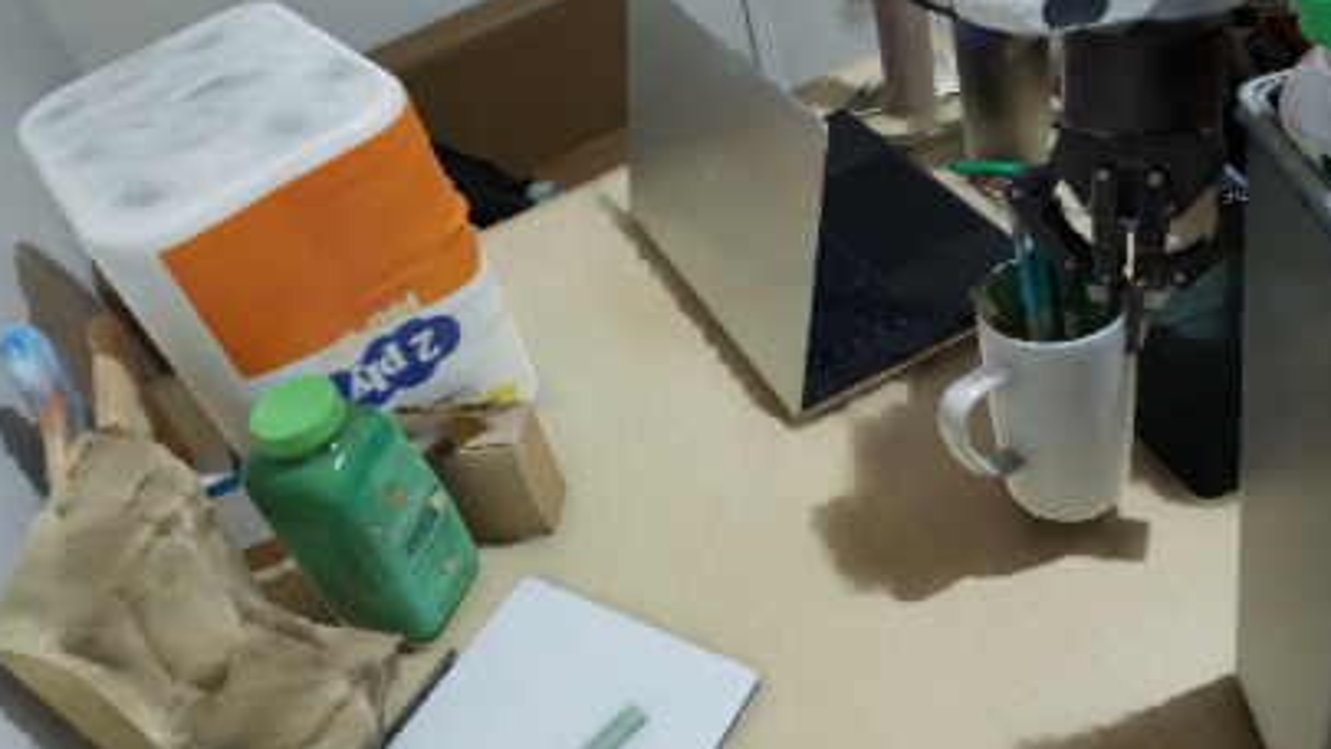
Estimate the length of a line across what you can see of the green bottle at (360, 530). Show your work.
Physical size ≈ 10.9 cm
Edges: (302, 572), (436, 477)
Size in the image = √((436 − 302)² + (572 − 477)²) = 164 px
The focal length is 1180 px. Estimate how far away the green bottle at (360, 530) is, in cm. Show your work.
Distance from the camera = focal length × physical size ÷ size in the image = 1180 × 10.9 ÷ 164 = 78.4 cm
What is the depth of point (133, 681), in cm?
61.0
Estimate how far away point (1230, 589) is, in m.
0.680
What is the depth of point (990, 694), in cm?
66.8
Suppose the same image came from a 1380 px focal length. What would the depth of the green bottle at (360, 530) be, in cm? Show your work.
Distance from the camera = focal length × physical size ÷ size in the image = 1380 × 10.9 ÷ 164 = 91.7 cm
